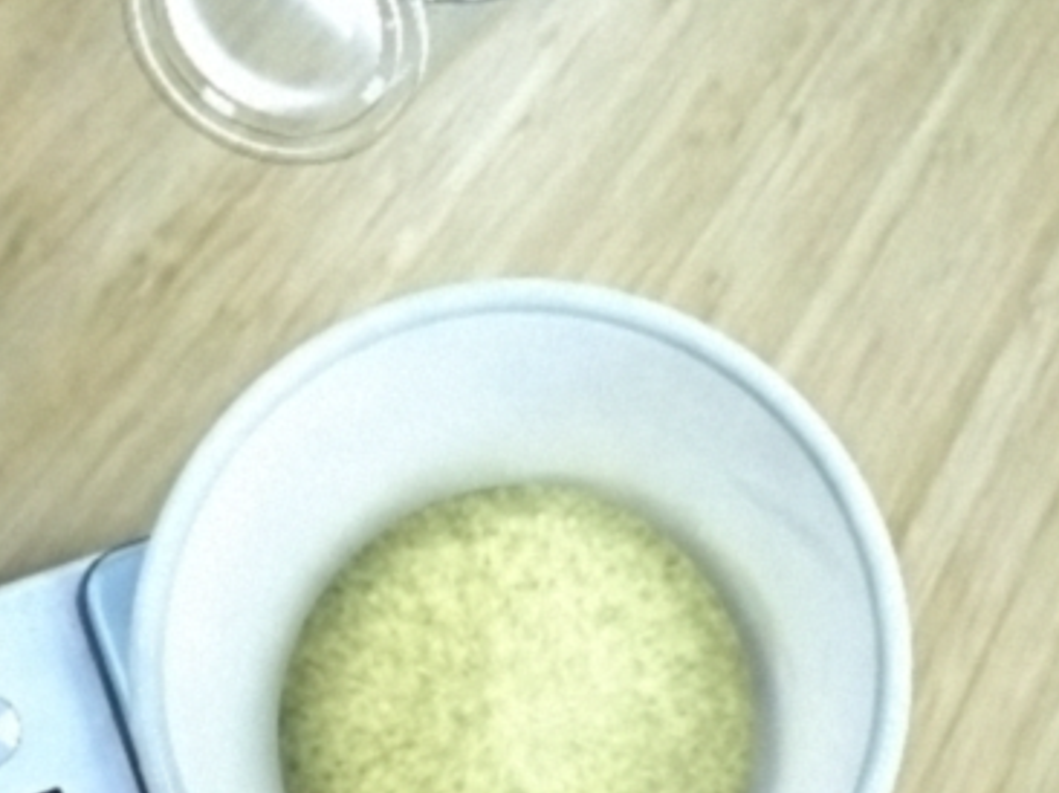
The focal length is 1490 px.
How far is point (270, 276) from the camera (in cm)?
36.8
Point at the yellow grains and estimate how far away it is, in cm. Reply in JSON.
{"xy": [522, 716], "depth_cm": 18.8}
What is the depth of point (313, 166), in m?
0.379
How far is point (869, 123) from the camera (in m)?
0.459
